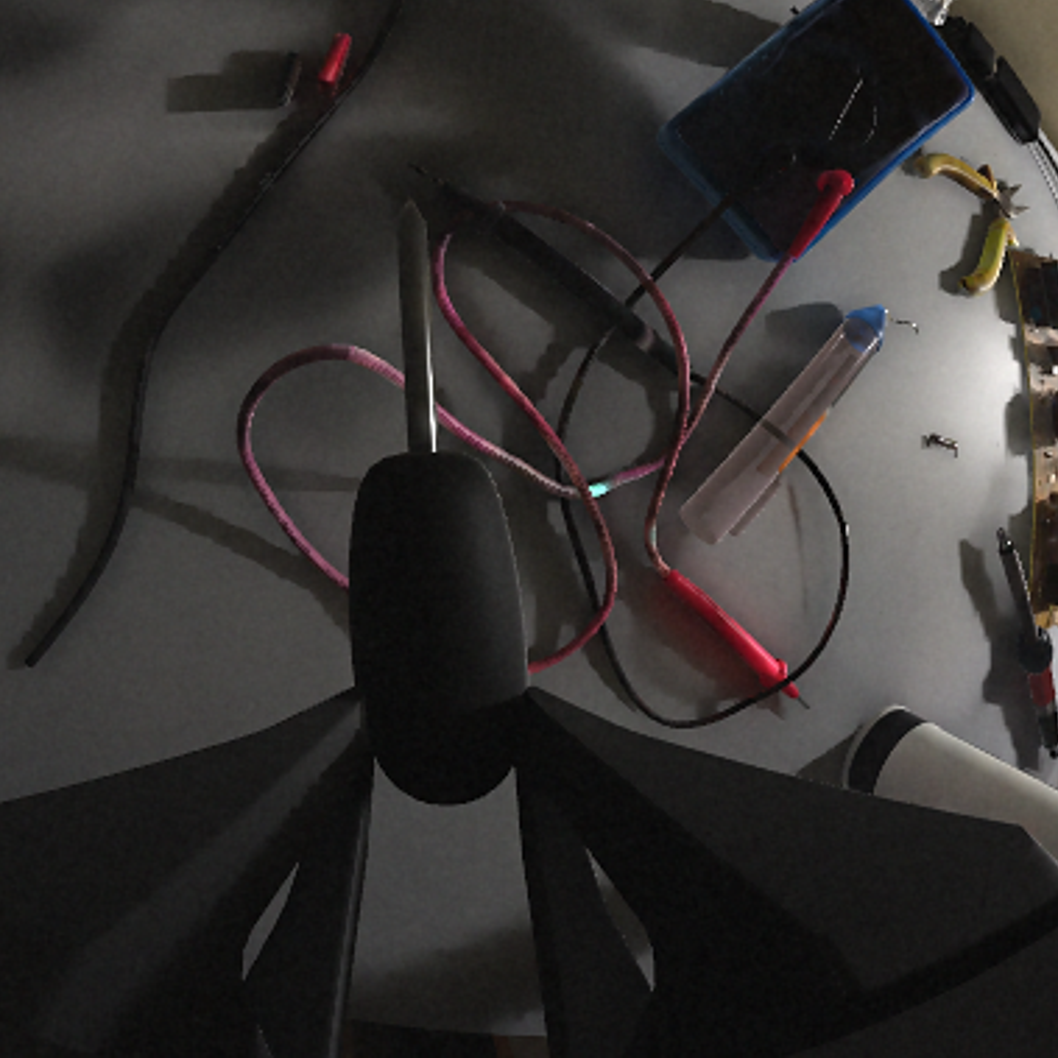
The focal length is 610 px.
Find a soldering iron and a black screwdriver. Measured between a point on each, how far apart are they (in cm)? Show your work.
Soldering iron: at (1031, 643), depth ≈ 24.7 cm
Black screwdriver: at (453, 743), depth ≈ 7.9 cm
Difference across the image ≈ 36.2 cm
Depth difference = 24.7 − 7.9 = 16.8 cm
Total distance = √(difference across the image² + depth difference²) = √(36.2² + 16.8²) = 39.9 cm
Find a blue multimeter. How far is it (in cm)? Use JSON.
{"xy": [808, 110], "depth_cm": 14.9}
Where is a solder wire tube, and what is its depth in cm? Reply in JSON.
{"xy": [827, 381], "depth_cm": 19.3}
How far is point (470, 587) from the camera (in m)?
0.08
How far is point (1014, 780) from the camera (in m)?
0.16
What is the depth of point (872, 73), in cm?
13.8
